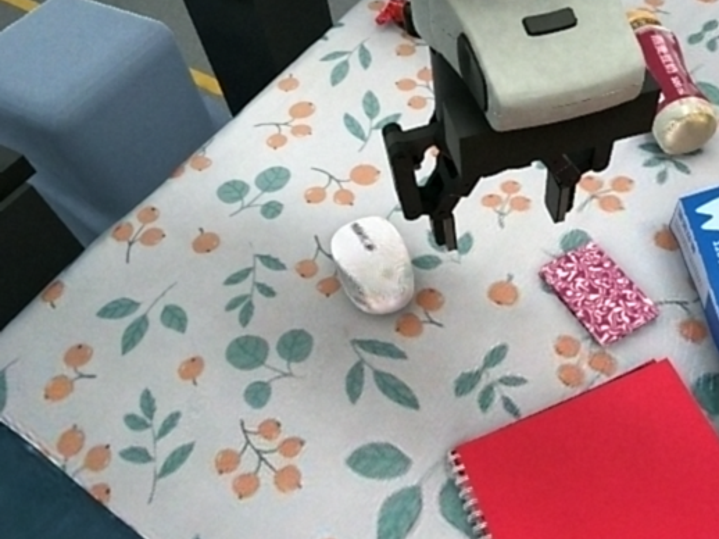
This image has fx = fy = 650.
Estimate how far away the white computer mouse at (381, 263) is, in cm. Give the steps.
True size ≈ 5.9 cm
Edges: (340, 277), (407, 255)
Size in the image = √((407 - 340)² + (277 - 255)²) = 71 px
Depth = focal length · true size / size in the image = 650 · 5.9 / 71 = 54.0 cm
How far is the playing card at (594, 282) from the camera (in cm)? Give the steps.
True size ≈ 8.6 cm
Edges: (569, 252), (632, 330)
Size in the image = √((632 - 569)² + (330 - 252)²) = 100 px
Depth = focal length · true size / size in the image = 650 · 8.6 / 100 = 55.9 cm
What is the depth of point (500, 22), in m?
0.259
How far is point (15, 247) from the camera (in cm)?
67.3
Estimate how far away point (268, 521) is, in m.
0.448
